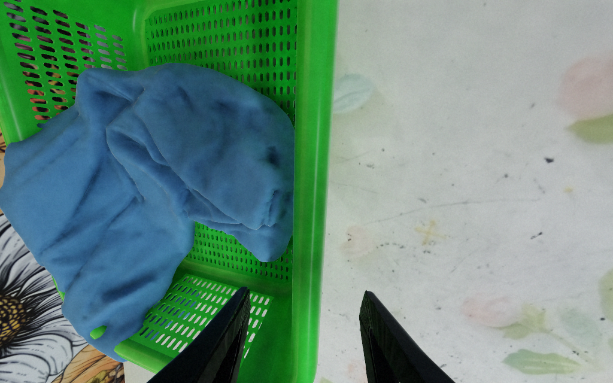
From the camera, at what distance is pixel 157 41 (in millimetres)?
206

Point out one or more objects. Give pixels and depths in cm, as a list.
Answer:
- green plastic basket (134, 21): 20.5 cm

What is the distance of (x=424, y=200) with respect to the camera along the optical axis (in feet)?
0.564

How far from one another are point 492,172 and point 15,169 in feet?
1.239

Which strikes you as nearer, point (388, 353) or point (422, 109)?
point (388, 353)

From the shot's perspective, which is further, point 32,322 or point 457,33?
point 32,322

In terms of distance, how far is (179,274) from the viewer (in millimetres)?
261

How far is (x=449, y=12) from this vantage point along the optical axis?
0.458 ft

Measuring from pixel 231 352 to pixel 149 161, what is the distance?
179 mm

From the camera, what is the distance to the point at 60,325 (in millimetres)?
316

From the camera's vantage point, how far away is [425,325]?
198 millimetres

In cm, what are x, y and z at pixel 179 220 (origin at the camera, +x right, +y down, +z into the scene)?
(-14.0, 3.2, 21.4)

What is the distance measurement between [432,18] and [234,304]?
0.220 m

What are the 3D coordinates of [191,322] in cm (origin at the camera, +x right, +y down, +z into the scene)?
(-12.1, 13.8, 20.5)

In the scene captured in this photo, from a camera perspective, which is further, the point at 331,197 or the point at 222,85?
the point at 331,197

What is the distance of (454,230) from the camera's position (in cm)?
17.1

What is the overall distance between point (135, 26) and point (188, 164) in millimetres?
179

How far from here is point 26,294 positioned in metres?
0.269
